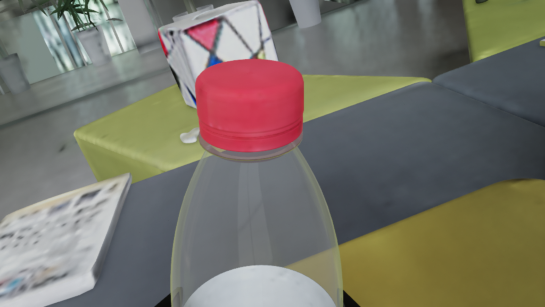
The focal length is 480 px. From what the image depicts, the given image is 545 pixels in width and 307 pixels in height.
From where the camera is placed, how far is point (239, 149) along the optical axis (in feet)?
0.438

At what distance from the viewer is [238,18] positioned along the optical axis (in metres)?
1.079

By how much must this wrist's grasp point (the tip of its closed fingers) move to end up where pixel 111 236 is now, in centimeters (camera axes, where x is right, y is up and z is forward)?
(-23.4, -6.6, 50.7)

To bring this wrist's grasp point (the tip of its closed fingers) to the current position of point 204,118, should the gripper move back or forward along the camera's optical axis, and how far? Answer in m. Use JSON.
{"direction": "back", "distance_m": 0.066}

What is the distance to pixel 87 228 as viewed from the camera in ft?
2.412

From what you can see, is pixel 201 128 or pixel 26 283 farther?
pixel 26 283

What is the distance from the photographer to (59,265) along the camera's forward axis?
65.6 cm

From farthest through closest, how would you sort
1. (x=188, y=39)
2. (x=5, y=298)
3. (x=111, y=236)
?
(x=188, y=39), (x=111, y=236), (x=5, y=298)

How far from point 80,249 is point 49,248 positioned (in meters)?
0.069

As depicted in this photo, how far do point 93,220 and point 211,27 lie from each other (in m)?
0.510

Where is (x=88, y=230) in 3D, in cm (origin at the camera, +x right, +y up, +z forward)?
(-28.2, -11.8, 72.8)

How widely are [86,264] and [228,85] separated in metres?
0.577

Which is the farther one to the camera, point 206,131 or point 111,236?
point 111,236

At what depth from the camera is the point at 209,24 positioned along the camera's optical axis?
3.459ft

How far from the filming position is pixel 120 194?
2.688 ft

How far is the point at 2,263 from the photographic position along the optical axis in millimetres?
713

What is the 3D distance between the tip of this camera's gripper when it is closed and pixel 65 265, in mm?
537

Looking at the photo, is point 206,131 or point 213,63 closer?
point 206,131

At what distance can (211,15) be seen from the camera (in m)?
1.094

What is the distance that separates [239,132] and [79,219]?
723 mm

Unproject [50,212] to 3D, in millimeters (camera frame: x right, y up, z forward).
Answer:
(-392, -105, 839)

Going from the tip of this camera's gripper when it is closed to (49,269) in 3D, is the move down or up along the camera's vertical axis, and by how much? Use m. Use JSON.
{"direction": "down", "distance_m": 0.102}

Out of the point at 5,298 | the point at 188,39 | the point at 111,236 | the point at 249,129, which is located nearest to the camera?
the point at 249,129

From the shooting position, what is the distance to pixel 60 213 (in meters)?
0.822

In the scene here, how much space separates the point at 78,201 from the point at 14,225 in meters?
0.115

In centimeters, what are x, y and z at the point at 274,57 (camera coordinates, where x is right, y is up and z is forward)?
(0.4, 22.8, 113.7)

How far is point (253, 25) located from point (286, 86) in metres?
1.005
